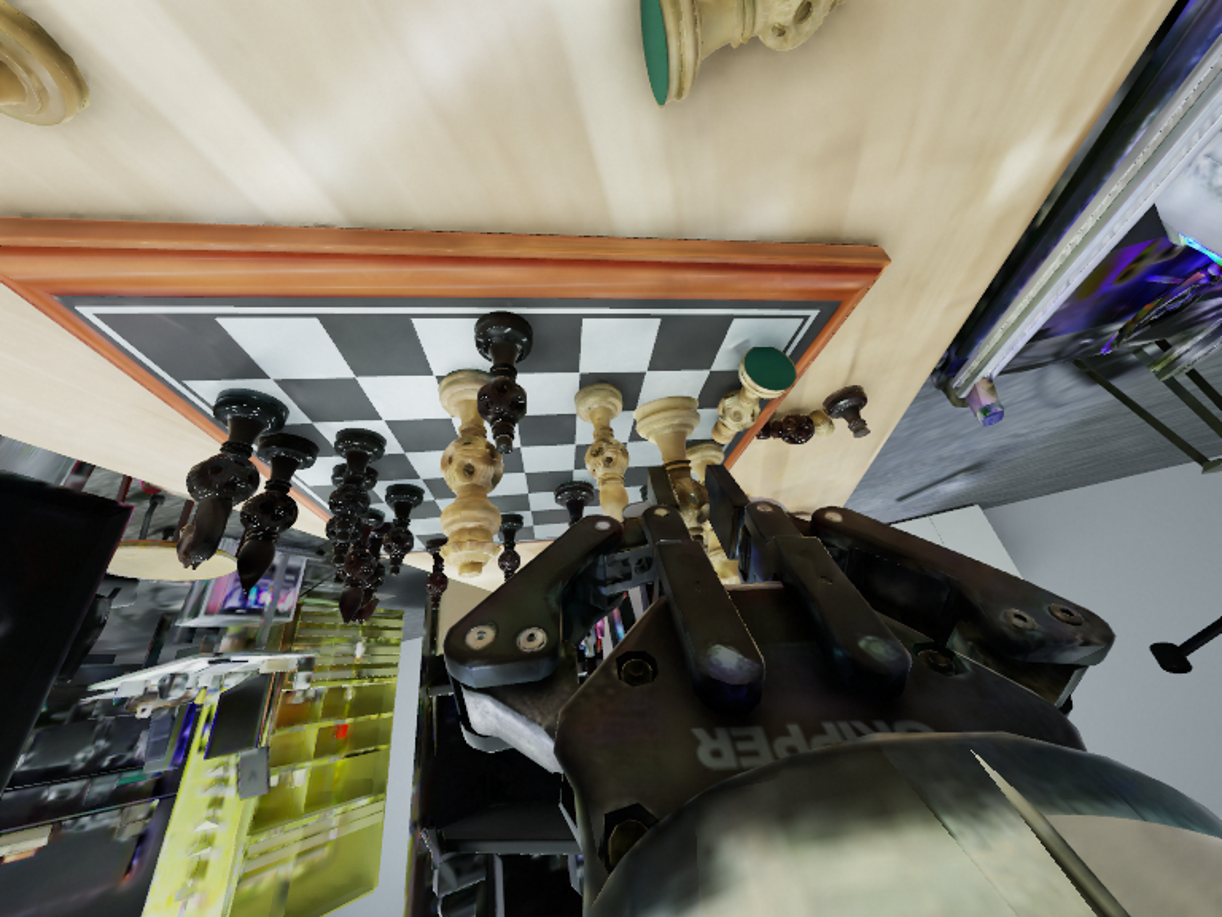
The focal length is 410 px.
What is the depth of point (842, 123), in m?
0.159
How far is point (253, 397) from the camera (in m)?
0.213
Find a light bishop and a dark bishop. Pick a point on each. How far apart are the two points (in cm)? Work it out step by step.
Light bishop: pixel (600, 409), depth ≈ 24.4 cm
Dark bishop: pixel (276, 451), depth ≈ 24.5 cm
Offset in the image plane ≈ 19.7 cm
Depth offset = 24.5 - 24.4 = 0.1 cm
Total distance = √(offset in the image plane² + depth offset²) = √(19.7² + 0.1²) = 19.7 cm
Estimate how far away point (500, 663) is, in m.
0.076
